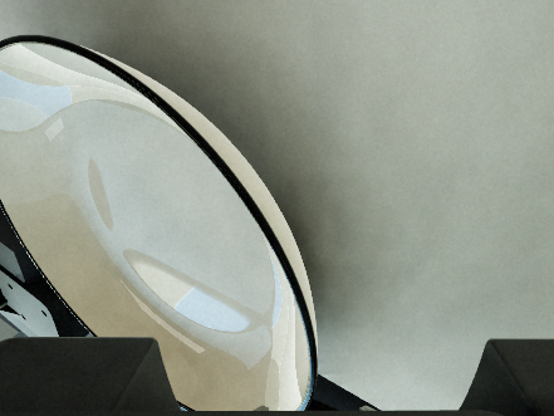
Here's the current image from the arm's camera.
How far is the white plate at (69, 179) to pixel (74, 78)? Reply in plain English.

A string stretched from the white plate at (69, 179) to pixel (74, 78) would measure 0.073 metres.

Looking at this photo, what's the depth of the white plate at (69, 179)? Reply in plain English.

The white plate at (69, 179) lies at roughly 0.221 metres from the camera.

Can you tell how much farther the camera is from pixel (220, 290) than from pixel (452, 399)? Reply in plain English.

Compared with pixel (452, 399), pixel (220, 290) is farther from the lens by 0.040 metres.

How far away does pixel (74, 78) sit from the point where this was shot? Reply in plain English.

Pixel (74, 78) appears at a camera distance of 0.162 metres.

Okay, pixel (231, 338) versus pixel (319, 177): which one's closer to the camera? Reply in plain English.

When pixel (231, 338) and pixel (319, 177) are compared by distance to the camera, the closer is pixel (319, 177).

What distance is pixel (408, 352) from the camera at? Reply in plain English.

From where the picture was taken, pixel (408, 352) is about 0.157 metres away.

